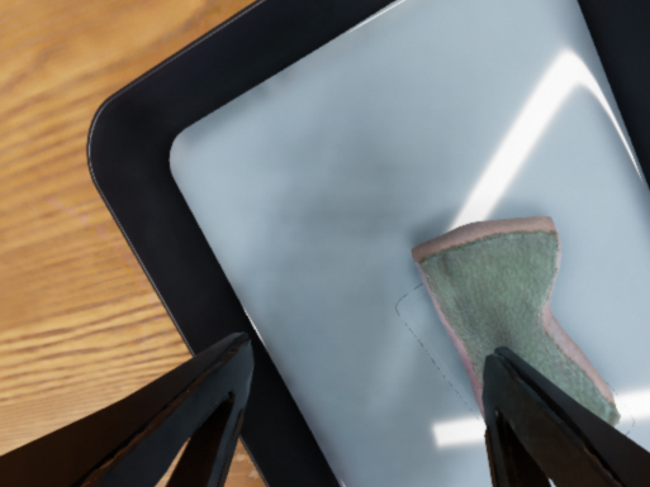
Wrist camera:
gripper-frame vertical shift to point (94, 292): down: 46 mm
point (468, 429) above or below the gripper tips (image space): below
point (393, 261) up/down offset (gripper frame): down: 13 mm
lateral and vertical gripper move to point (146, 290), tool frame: left: 115 mm, down: 42 mm
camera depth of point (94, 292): 200 mm
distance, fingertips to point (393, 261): 72 mm
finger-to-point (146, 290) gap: 152 mm
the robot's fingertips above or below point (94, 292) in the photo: below
